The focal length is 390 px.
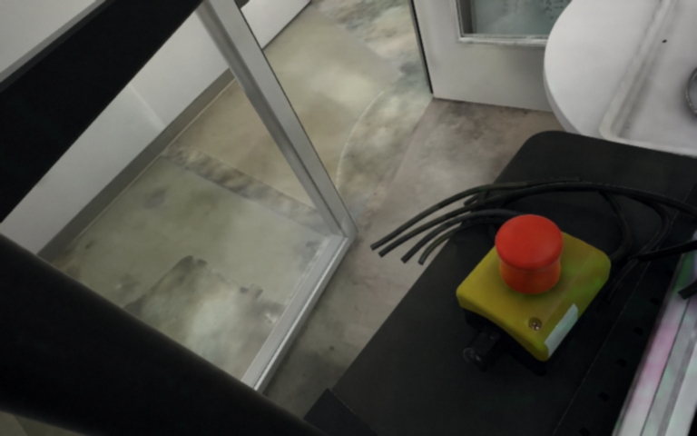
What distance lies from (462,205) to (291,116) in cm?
73.1

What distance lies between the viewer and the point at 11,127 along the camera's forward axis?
11.7cm

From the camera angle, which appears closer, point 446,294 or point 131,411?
point 131,411

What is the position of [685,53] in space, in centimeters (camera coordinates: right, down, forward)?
(53.1, -25.9, 61.6)

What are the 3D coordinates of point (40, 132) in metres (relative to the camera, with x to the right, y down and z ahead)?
(-0.098, -0.027, 0.124)

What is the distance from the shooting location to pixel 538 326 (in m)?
0.239

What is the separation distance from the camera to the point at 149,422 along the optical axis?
0.431ft

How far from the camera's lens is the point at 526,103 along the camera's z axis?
5.446 feet

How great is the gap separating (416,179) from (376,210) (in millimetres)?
219

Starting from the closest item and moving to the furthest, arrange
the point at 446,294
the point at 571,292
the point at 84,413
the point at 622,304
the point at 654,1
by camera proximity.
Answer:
the point at 84,413, the point at 571,292, the point at 622,304, the point at 446,294, the point at 654,1

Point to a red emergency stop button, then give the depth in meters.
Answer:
(520,261), 0.224 meters

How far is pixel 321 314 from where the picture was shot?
1.392m

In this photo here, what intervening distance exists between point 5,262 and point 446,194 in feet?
5.020

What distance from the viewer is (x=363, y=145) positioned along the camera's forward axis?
1.929m

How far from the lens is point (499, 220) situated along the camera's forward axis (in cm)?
34.5

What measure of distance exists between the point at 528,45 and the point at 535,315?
59.61 inches

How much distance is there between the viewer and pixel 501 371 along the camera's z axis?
28.1 cm

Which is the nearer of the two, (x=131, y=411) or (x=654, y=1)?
(x=131, y=411)
